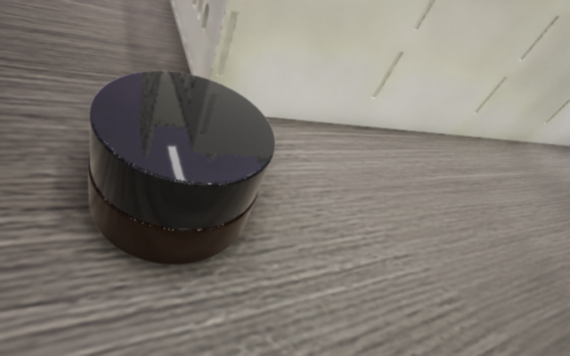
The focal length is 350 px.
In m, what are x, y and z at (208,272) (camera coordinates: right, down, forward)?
(-0.021, 0.026, 0.096)

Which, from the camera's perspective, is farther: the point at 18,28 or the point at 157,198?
the point at 18,28

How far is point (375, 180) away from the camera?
15.7 cm

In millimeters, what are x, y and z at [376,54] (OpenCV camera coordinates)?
(40, -55, 154)

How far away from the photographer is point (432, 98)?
188mm

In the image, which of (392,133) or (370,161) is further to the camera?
(392,133)

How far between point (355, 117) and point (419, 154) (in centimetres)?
4.2

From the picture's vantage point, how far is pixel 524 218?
0.179m

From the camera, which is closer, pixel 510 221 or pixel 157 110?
pixel 157 110

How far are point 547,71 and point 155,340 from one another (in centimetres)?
24.4

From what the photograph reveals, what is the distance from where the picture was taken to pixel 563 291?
0.147 m

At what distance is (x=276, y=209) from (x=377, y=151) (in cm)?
7.6

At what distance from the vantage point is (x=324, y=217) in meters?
0.128

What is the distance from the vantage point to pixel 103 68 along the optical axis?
145 millimetres

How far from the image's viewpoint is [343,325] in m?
0.099

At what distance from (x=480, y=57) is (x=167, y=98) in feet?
0.531

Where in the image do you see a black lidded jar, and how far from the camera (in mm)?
(181, 241), 85 mm

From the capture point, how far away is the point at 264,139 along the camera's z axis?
0.302 feet
